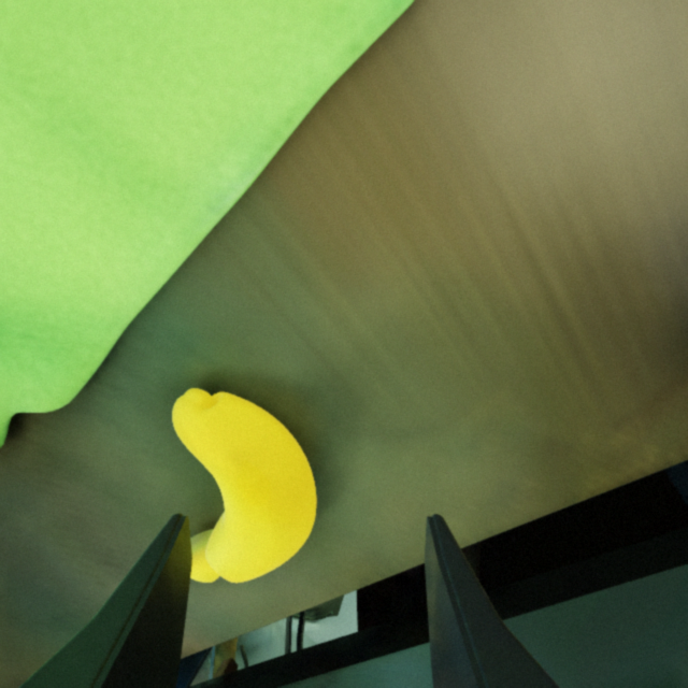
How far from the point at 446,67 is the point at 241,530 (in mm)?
106

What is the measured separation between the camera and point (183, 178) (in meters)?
0.103

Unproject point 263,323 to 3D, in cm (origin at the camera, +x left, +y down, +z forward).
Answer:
(1.7, -0.5, 12.5)

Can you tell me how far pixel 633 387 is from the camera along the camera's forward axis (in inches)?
5.54

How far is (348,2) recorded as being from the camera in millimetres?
88

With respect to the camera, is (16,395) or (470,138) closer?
(470,138)

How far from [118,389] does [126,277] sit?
0.032 metres

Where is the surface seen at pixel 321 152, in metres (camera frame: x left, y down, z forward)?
(0.004, -0.034, 0.104)

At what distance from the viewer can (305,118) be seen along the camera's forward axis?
0.328ft

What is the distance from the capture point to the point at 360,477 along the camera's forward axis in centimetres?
15.6

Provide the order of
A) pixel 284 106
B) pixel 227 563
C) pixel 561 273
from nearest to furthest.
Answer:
pixel 284 106, pixel 561 273, pixel 227 563

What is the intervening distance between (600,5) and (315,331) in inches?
3.05

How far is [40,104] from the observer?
3.73 inches

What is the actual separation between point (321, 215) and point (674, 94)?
0.065m

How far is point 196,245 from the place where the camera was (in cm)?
11.1

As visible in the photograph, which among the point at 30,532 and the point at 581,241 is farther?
the point at 30,532

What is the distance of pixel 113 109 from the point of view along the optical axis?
9.6 cm
